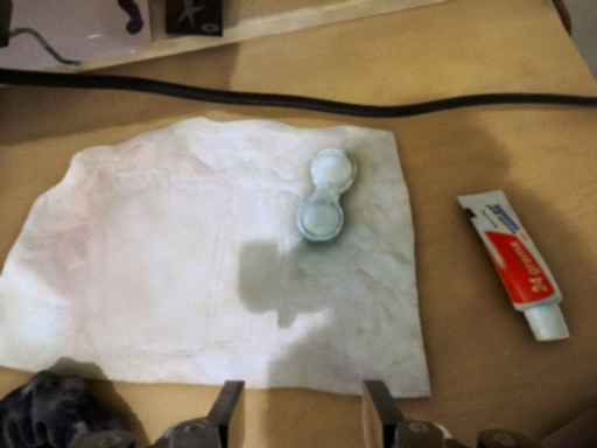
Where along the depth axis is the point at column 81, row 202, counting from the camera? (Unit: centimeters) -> Around 25.4 centimeters
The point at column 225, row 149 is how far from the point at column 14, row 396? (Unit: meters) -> Around 0.193 meters
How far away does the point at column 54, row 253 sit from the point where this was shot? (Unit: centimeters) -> Around 24.9 centimeters
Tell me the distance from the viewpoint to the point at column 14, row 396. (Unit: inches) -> Around 7.9 inches
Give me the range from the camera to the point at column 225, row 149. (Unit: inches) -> Around 10.8 inches
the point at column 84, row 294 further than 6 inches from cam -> Yes
